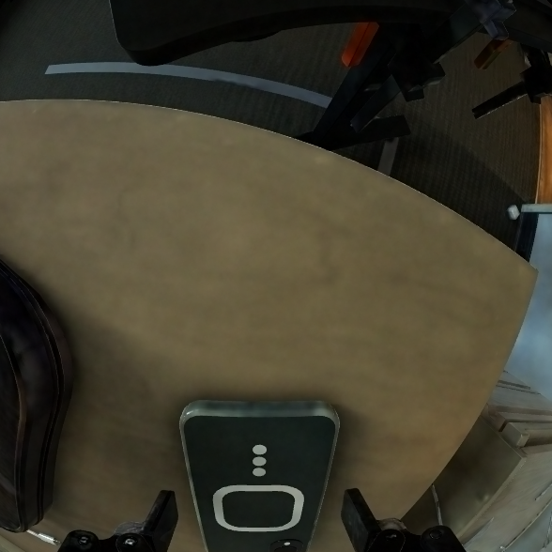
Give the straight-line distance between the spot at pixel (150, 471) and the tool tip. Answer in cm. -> 6.4
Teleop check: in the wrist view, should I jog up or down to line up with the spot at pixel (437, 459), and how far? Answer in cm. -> 0.2 up
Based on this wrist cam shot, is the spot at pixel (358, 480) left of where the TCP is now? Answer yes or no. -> no
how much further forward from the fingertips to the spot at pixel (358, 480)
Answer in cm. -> 0.8
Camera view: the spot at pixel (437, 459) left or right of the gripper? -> right
